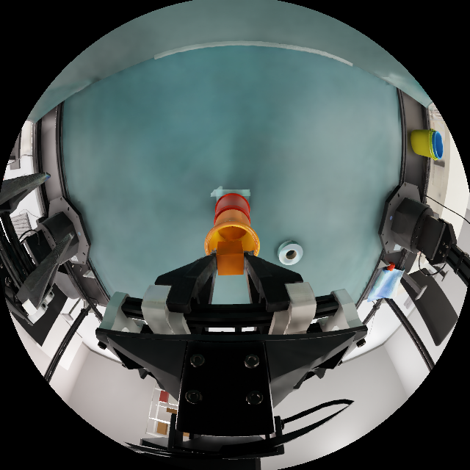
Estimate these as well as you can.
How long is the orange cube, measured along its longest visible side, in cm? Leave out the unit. 3.4
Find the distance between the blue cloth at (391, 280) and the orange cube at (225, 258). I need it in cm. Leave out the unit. 62.3
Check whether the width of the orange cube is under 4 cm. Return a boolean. True
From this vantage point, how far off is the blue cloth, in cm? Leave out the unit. 37.5
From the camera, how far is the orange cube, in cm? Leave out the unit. 14.6
